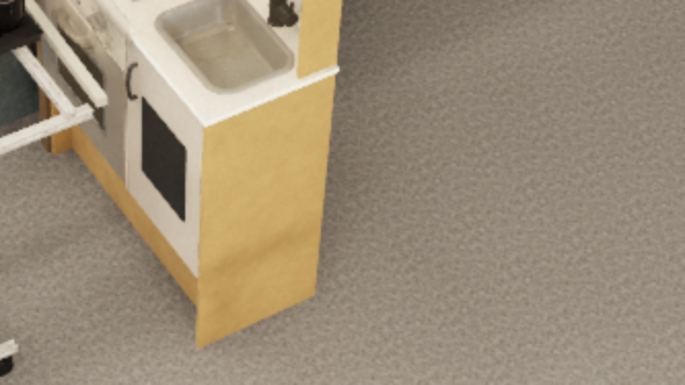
Q1. How much distance separates the camera from the point at (408,15)? Report lengths in feet. Tell me briefly.
A1. Somewhere near 16 feet.

Q2. How much distance separates the camera from the white door at (149,116)? Report lengths in feet. Tell me briefly.
A2. Somewhere near 13 feet.

Q3. How much distance separates the camera from the point at (609,295)? Report lengths in feet. Tell me briefly.
A3. Somewhere near 14 feet.

